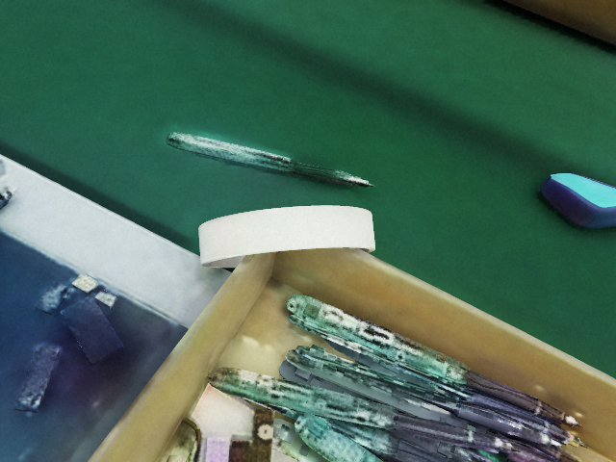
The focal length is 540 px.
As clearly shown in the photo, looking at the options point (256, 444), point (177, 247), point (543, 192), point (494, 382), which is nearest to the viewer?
point (256, 444)

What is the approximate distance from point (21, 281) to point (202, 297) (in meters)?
0.09

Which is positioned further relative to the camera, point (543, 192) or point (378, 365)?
point (543, 192)

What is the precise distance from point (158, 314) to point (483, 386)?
0.540ft

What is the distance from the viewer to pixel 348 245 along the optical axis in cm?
24.0

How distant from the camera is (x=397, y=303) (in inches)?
10.24

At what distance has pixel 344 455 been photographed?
0.760 ft

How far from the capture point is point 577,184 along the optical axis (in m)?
0.36

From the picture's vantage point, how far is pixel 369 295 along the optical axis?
26.5 cm

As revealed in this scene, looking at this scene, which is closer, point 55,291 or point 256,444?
point 256,444

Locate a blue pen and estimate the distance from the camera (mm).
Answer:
[585,197], 353 mm

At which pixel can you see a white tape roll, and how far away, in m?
(313, 224), 0.233 m

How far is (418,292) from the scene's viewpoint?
0.815ft

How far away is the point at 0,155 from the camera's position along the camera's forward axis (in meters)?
0.32

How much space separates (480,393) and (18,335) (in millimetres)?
224

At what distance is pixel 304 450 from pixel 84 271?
14.5cm

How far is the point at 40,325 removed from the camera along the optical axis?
0.26m

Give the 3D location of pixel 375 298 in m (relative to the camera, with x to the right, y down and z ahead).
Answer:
(0.033, 0.033, 0.265)

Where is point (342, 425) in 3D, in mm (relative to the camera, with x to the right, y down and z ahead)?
(16, 89, 246)
